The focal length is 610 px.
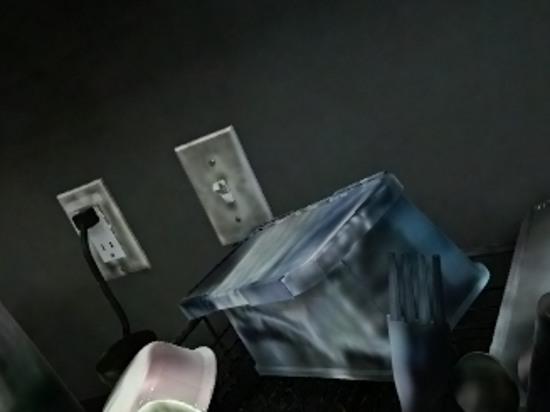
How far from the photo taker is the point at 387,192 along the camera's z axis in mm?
377

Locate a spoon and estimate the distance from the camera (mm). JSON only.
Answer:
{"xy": [493, 397], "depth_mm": 280}

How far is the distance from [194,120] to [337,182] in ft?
0.47

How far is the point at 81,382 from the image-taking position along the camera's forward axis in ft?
2.56

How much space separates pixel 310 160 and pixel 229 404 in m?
0.25

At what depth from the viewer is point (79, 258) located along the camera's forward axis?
2.241ft

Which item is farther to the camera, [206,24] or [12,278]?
[12,278]

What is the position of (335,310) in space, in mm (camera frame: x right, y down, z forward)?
(36, 63, 369)

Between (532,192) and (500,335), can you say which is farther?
(532,192)

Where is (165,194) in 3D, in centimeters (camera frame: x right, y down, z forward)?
(-11.2, -1.2, 60.9)

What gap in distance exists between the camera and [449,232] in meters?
0.54

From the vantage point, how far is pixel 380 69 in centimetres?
49.6

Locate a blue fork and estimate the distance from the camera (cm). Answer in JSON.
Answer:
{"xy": [423, 348], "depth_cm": 29.5}

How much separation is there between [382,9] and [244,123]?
0.15 meters

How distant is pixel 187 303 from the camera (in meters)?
0.48

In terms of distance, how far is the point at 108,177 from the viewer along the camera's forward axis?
2.036ft

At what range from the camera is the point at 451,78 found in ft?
1.59

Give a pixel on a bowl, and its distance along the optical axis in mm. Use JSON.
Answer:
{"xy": [172, 374], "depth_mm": 422}

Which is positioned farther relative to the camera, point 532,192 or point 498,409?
point 532,192

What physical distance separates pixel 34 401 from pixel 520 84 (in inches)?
20.08
